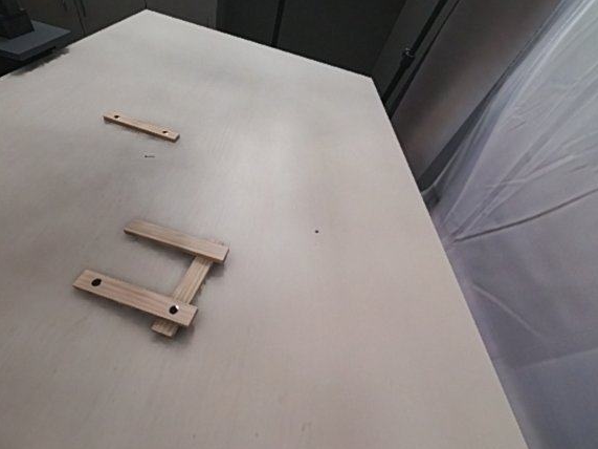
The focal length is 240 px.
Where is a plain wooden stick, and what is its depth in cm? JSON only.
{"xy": [140, 228], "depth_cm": 25.3}
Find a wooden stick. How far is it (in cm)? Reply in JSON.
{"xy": [155, 129], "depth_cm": 35.9}
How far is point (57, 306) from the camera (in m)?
0.201
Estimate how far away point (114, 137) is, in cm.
33.9
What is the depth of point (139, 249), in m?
0.247
